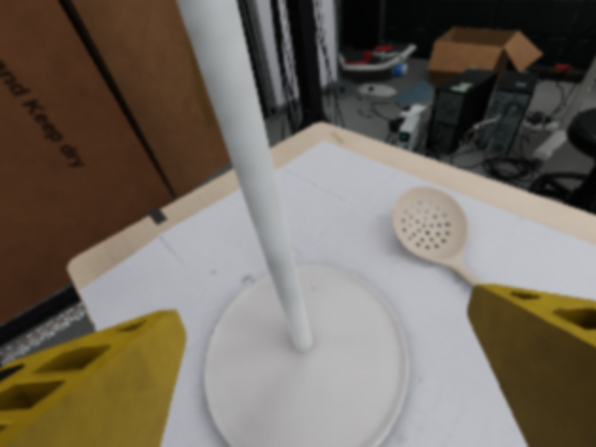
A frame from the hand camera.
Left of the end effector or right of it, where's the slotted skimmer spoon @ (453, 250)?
right
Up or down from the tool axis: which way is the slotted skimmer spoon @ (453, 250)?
down
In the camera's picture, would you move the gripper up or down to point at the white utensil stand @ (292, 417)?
down
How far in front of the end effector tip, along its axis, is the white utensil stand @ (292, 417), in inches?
3 in
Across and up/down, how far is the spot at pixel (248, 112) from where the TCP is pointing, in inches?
1 in to the left / 2 in up
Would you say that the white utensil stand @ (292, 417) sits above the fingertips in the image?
no
